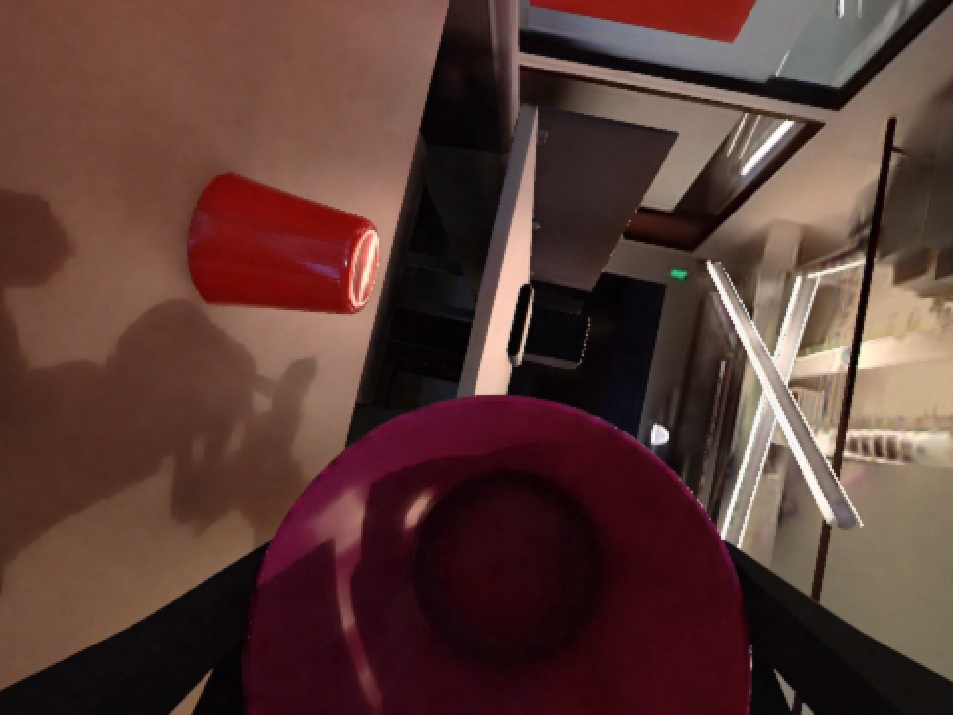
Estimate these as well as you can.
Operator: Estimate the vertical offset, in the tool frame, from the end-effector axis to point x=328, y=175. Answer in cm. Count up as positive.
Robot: 2.3
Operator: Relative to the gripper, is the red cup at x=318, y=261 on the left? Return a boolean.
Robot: True
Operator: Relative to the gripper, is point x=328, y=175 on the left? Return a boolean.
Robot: True
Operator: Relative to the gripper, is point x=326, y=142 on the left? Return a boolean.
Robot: True
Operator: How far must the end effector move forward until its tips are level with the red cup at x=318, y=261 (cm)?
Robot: 21.6
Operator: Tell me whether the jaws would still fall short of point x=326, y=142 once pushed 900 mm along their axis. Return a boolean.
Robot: False
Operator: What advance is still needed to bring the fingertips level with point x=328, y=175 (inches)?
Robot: 15.5
